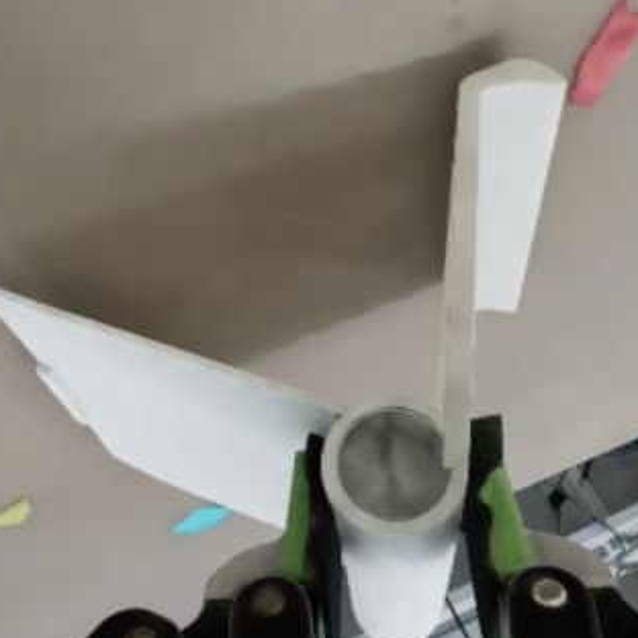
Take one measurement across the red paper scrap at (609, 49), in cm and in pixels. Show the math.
True span ≈ 3.0 cm
Edge pixels: (576, 104), (630, 16)
Apparent span = sqrt((630 - 576)^2 + (104 - 16)^2) = 103 px
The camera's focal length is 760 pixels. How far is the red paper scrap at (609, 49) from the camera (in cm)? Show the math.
Depth = focal length * true span / apparent span = 760 * 3.0 / 103 = 22.1 cm
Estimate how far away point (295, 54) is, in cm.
17.2
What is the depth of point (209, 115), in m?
0.174
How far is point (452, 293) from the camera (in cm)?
15.1
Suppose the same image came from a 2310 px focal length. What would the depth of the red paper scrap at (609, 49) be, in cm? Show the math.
Depth = focal length * true span / apparent span = 2310 * 3.0 / 103 = 67.3 cm
